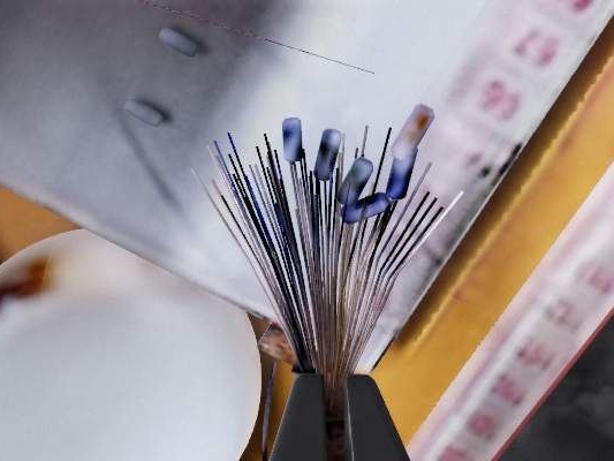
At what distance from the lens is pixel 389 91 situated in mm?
134

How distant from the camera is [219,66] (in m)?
0.134

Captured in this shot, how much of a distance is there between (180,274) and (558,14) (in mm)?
76

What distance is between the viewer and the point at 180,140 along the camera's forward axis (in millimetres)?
138

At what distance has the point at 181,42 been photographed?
12.9 centimetres

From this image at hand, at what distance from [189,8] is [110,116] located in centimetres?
2.3

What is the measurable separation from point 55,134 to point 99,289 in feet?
0.090

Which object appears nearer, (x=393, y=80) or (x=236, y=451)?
(x=393, y=80)

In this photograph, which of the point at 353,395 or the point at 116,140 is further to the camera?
the point at 116,140

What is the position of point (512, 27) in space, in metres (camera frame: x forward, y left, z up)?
(0.130, -0.032, 0.032)

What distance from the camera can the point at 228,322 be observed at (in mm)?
152

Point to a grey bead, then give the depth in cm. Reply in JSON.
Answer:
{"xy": [148, 113], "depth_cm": 13.3}

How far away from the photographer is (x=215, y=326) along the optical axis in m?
0.149

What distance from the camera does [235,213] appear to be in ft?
0.467

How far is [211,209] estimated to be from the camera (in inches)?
5.60

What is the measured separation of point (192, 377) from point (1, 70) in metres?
0.060

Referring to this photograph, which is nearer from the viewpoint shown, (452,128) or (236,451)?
(452,128)

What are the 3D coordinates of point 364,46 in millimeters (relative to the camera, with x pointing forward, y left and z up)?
(132, -9, 29)
